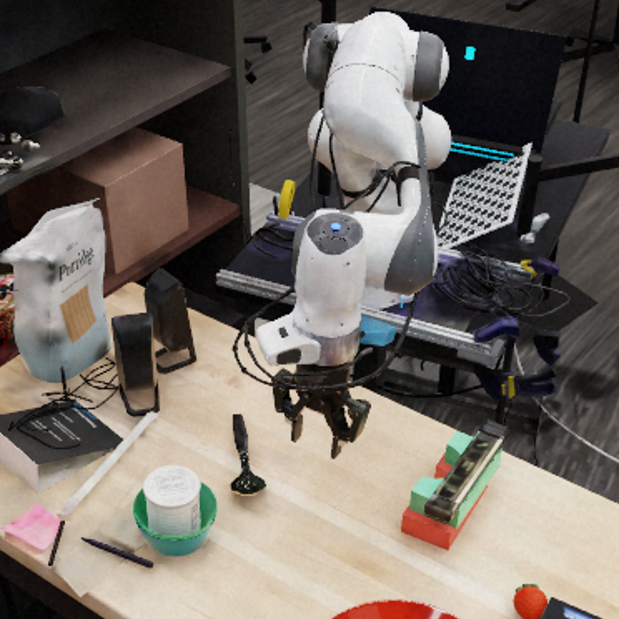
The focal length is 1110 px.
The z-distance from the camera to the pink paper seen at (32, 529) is 1.58 meters.
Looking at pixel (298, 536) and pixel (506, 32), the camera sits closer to pixel (298, 536).
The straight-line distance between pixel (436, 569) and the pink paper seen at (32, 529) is 0.58 meters.
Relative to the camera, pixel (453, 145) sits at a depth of 2.52 meters.
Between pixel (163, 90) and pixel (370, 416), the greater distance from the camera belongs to pixel (163, 90).
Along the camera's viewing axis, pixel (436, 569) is 1.54 meters out.
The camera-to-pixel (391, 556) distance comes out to 1.55 meters.
